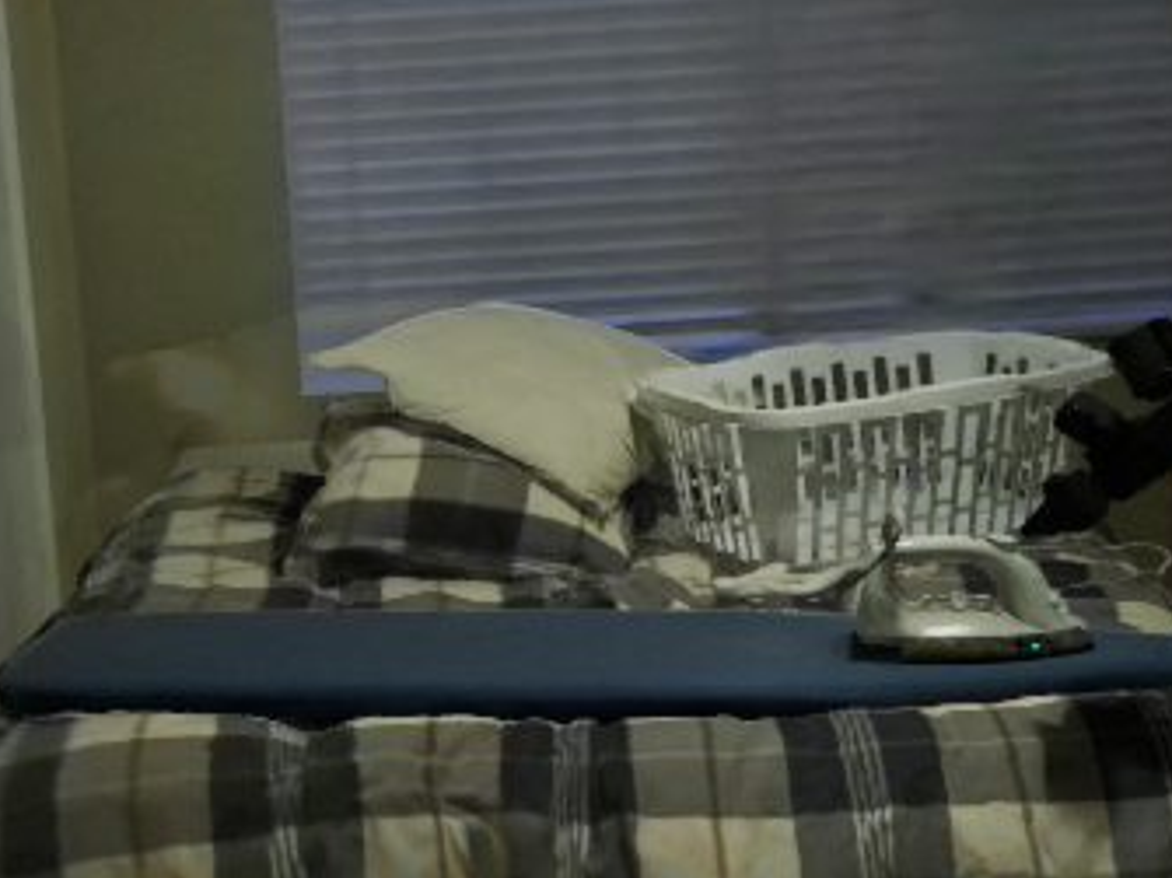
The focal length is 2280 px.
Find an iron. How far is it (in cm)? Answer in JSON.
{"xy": [893, 617], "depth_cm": 244.1}
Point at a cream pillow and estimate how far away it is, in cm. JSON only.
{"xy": [540, 397], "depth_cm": 314.0}
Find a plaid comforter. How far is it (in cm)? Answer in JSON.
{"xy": [509, 851], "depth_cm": 223.9}
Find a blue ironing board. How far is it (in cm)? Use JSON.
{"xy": [582, 662], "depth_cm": 248.9}
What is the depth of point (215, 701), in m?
2.458
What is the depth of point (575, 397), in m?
3.168
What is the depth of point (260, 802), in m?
2.297
